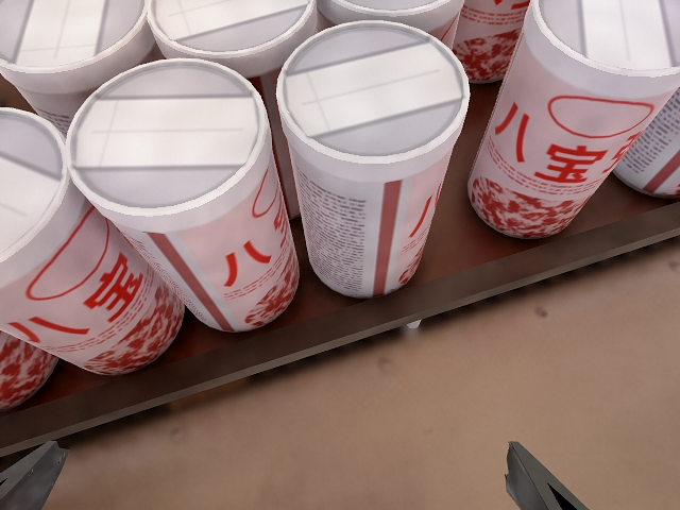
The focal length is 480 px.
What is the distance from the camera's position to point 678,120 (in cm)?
23.6

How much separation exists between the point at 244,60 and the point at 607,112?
136 millimetres

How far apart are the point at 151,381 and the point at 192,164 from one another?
0.423 ft

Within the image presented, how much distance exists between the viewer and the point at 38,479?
82mm

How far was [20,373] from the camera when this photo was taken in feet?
0.722

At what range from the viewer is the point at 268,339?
0.239m

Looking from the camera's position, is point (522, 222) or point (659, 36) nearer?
point (659, 36)

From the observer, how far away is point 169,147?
15.4 centimetres

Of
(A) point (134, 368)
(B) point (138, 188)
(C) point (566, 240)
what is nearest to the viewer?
(B) point (138, 188)

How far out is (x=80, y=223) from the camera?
0.156 m

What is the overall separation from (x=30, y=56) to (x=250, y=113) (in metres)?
0.088

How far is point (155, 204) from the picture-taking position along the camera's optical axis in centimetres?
14.4

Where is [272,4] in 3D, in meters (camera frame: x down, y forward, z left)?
(-0.097, 0.184, 0.026)

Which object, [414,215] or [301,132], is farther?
[414,215]

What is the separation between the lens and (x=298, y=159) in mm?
171

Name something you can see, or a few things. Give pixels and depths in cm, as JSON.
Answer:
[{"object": "white lidded can", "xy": [207, 236], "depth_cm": 16.0}]

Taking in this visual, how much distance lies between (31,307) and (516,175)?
0.682ft

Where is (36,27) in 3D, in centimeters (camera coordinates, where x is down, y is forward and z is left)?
(-8.7, 18.1, 11.5)
